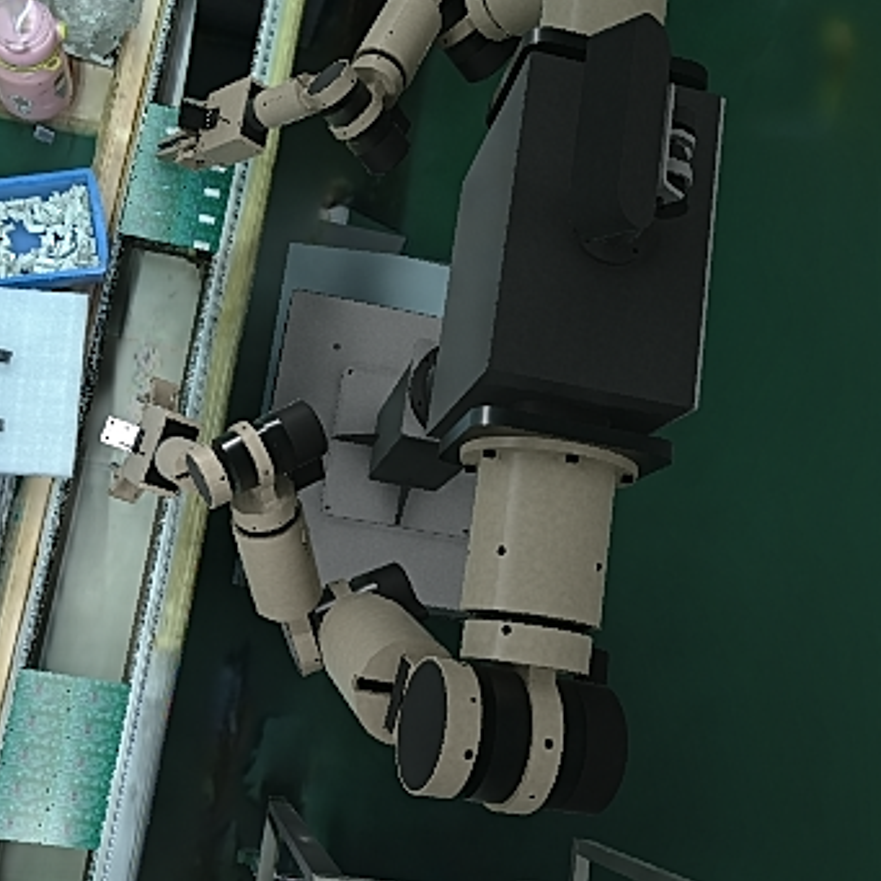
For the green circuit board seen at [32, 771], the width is twelve centimetres.
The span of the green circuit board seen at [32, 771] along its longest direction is eighteen centimetres.
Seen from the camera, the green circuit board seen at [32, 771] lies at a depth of one hundred twenty-six centimetres.
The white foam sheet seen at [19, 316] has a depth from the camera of one hundred twenty-eight centimetres.
